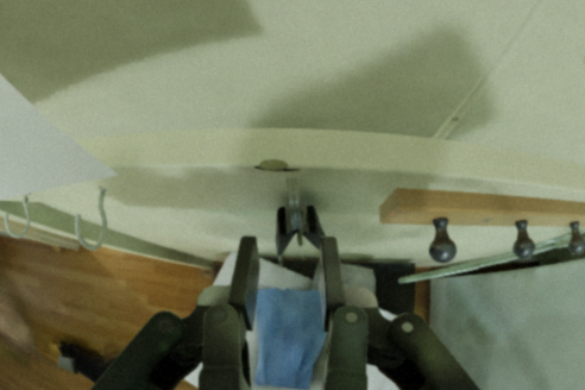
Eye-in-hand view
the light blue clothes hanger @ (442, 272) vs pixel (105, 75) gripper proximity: Pixel (105, 75).
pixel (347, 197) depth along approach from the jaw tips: 60 millimeters.
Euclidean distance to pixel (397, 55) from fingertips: 97 millimeters.
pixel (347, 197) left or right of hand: Right.
